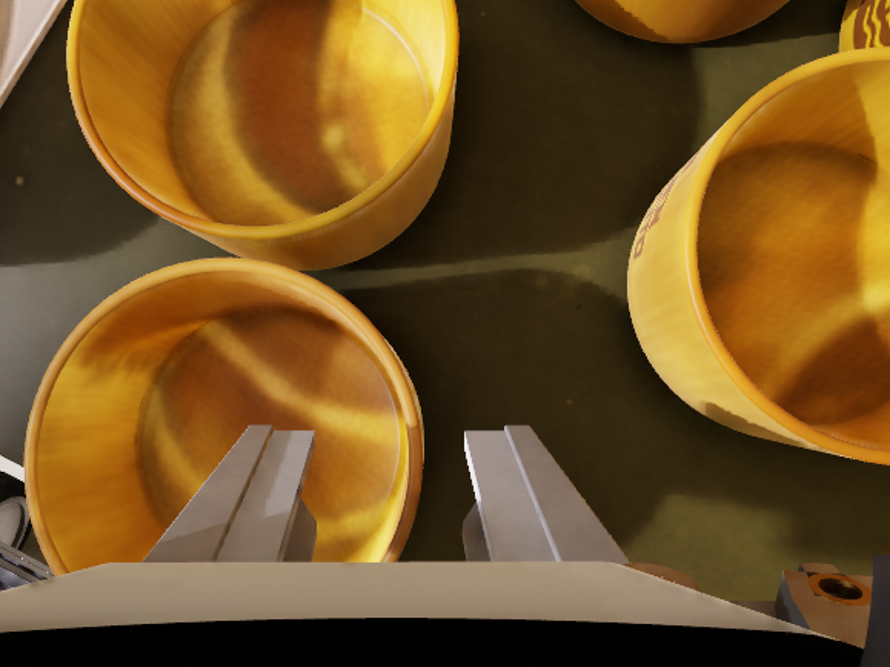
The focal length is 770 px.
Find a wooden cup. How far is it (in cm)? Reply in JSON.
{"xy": [338, 13], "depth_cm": 21.4}
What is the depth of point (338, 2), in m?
0.21
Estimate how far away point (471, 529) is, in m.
0.14
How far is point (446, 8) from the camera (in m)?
0.16
